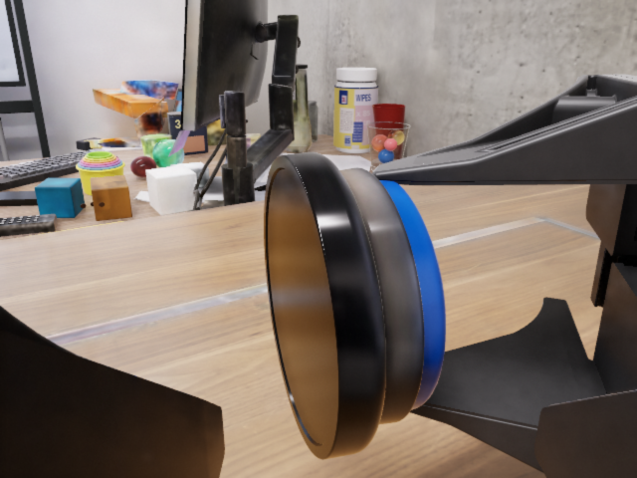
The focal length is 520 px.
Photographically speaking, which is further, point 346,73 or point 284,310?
point 346,73

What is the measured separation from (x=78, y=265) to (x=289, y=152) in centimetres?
85.6

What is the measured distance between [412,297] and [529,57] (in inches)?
37.09

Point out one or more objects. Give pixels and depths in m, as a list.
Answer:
- blue cube (70, 198): 0.820 m
- black remote control (35, 226): 0.764 m
- brown wooden block (115, 190): 0.814 m
- blue button (360, 309): 0.114 m

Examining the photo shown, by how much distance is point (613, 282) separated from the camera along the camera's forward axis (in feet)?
0.596

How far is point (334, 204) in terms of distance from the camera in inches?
4.80

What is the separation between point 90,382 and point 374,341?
0.248 ft

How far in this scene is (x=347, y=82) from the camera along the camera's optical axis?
4.163ft

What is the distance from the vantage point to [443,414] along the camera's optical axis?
6.58 inches

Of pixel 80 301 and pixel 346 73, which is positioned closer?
pixel 80 301

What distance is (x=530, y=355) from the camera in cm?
19.7

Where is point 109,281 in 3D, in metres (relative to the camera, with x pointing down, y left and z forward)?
(0.041, 0.201, 0.498)

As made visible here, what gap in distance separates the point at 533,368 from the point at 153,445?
16.0 cm

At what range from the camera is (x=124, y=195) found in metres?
0.822

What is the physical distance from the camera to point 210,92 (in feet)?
3.218

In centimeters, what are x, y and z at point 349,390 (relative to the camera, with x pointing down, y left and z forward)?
(3.4, -0.7, 11.6)

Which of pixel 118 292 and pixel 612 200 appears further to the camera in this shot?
pixel 118 292

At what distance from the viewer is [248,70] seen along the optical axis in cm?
117.3
